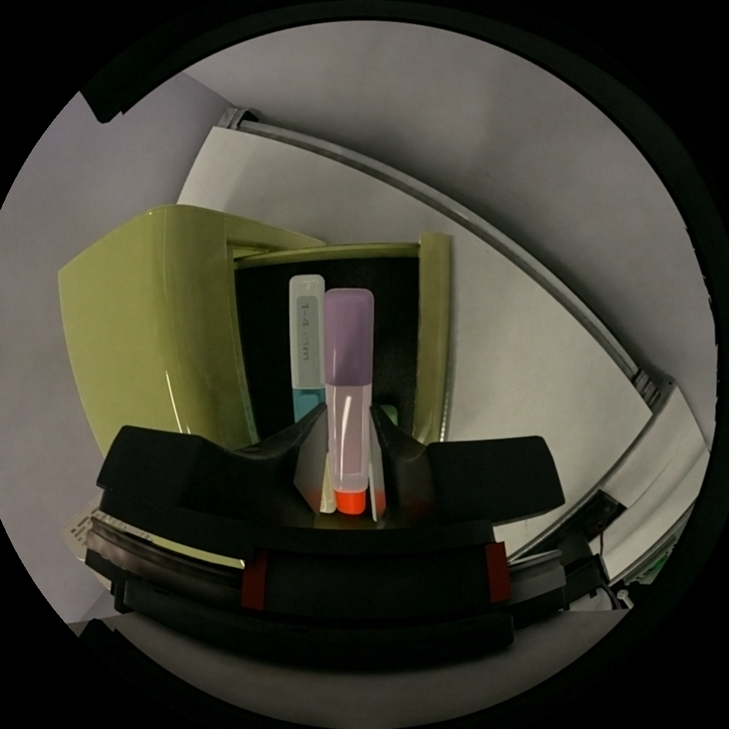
which farther the surface at 255,588 vs the purple capped highlighter at 352,474: purple capped highlighter at 352,474
which farther the surface at 441,149 vs the surface at 243,231: surface at 441,149
direct distance the purple capped highlighter at 352,474–the surface at 205,310 (cm): 11.5
straight-line distance the surface at 243,231 to the surface at 621,500 (cm): 58.5
